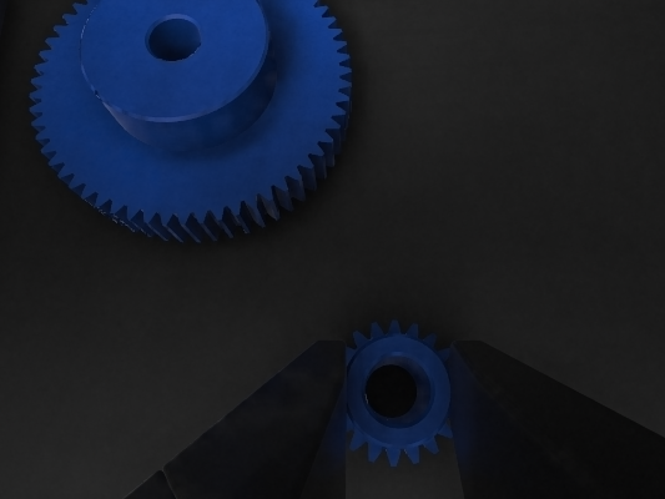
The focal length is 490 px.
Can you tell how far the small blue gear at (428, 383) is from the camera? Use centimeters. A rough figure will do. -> 7
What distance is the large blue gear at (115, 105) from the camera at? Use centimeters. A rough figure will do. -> 8
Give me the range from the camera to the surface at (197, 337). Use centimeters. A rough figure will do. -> 9
